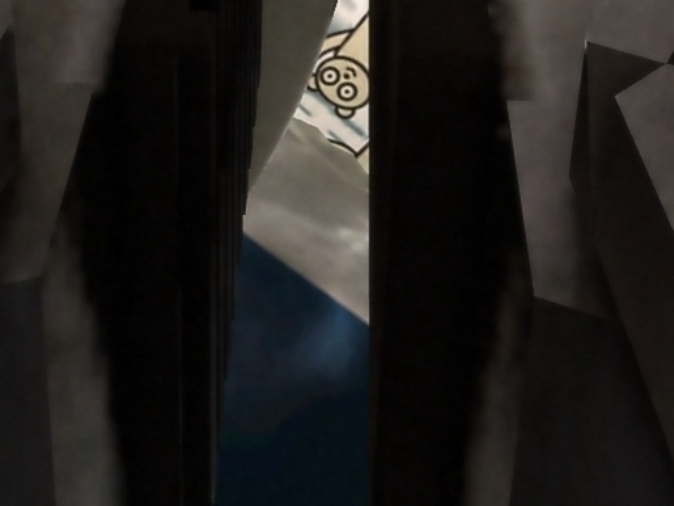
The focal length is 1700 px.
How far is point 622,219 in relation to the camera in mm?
39

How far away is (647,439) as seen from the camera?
0.138 feet

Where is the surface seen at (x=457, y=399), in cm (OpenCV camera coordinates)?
(0.4, 0.5, 5.9)

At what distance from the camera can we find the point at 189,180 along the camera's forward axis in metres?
0.056

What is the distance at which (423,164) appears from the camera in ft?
0.177

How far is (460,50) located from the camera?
0.053 meters

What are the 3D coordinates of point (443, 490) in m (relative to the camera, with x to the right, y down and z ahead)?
(0.004, 0.009, 0.062)

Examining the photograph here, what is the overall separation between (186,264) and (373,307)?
1.3cm

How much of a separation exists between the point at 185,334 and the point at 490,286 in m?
0.013

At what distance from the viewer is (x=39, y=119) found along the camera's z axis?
47mm

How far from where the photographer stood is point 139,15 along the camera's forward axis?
0.178 feet

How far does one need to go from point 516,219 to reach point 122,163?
15 mm

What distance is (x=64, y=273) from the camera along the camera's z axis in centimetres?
4.5

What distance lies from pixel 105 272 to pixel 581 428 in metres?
0.018

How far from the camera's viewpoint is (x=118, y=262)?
0.185 ft

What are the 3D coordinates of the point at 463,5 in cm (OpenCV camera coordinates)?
(0.4, -0.8, 5.6)
